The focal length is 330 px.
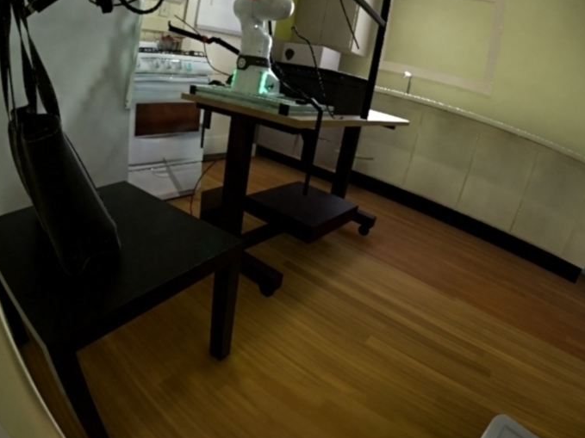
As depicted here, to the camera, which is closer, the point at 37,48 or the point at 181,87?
the point at 37,48

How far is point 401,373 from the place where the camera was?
42.45 inches

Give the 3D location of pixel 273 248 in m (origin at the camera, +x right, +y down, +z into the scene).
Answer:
(-0.100, 0.155, 1.754)

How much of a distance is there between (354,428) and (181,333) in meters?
0.657

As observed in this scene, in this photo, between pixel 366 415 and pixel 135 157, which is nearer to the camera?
pixel 366 415

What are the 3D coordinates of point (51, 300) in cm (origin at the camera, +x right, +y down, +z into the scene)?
(-45.1, 15.5, 49.8)

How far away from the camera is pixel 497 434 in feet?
2.304

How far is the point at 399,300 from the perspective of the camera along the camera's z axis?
1509 mm

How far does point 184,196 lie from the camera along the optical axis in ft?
7.013

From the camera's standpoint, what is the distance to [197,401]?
2.759 feet

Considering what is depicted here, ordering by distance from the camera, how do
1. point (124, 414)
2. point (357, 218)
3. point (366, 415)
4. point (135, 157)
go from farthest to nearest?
1. point (357, 218)
2. point (135, 157)
3. point (366, 415)
4. point (124, 414)

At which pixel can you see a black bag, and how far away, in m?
(45, 164), 0.432 m

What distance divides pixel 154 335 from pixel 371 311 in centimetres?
89.9

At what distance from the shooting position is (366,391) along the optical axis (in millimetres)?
985

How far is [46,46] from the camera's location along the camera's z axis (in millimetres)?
926

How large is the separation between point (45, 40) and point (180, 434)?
144.8 cm

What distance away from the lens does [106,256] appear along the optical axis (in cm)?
66.6

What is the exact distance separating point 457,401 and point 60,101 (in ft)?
6.307

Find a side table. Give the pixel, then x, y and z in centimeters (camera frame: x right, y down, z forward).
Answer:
(127, 285), at (-32.8, 13.4, 60.2)
